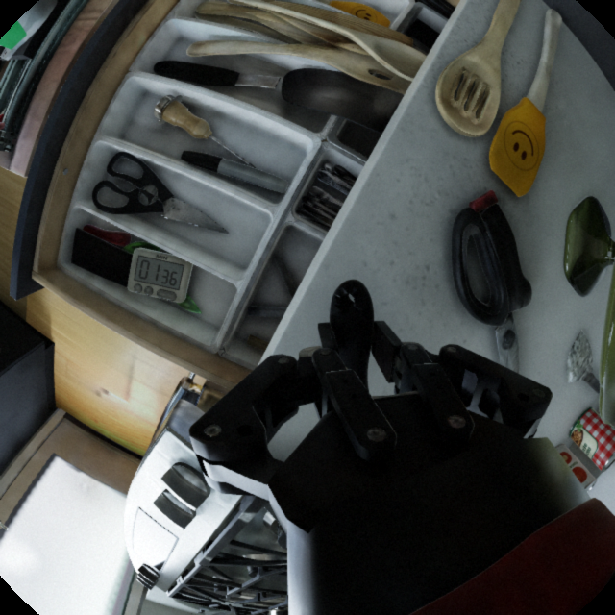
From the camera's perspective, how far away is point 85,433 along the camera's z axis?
126.9 cm

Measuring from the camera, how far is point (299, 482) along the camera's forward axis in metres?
0.061

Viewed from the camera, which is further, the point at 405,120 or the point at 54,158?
the point at 54,158

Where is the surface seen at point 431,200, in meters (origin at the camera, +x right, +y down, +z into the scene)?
(0.094, -0.081, 0.189)

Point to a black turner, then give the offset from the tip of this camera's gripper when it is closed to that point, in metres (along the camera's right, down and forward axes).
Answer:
(360, 102), offset (0.032, -0.243, 0.078)

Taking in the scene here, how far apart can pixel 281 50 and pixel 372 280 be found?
0.279 metres

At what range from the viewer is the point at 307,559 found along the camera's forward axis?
0.036 metres

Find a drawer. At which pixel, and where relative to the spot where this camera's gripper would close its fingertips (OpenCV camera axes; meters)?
[60,132], offset (-0.312, -0.220, 0.018)

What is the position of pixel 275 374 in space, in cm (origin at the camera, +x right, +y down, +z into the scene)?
(-1.3, 2.6, 10.7)

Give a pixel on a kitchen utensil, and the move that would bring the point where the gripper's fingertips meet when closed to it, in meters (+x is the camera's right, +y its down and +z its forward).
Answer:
(519,163), offset (0.153, -0.140, -0.001)

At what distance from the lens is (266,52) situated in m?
0.224

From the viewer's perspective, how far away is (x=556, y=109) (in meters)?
0.156

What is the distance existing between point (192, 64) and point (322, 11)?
17.8cm

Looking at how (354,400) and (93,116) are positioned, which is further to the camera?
(93,116)

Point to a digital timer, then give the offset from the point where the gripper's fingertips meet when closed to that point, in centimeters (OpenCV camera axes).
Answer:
(158, 280), offset (-21.9, -5.3, 15.6)

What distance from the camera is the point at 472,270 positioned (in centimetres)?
20.9

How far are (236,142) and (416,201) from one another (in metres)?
0.239

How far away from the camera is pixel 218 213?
329 mm

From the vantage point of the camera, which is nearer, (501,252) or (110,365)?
(501,252)

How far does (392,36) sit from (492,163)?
0.696ft

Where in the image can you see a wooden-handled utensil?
(168, 110)

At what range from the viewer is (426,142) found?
0.570 feet

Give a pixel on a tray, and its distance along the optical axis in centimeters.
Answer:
[286,235], 34.4 centimeters
